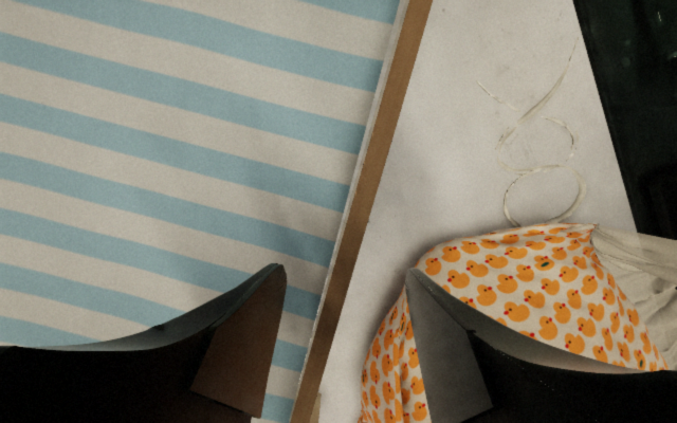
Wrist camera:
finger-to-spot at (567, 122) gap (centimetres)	28.1
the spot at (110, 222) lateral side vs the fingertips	left
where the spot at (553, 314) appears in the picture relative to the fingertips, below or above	below
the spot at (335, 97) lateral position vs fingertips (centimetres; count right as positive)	-0.9
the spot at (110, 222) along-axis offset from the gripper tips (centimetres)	5.0
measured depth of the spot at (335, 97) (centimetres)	18.1
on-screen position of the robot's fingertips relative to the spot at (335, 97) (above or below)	below
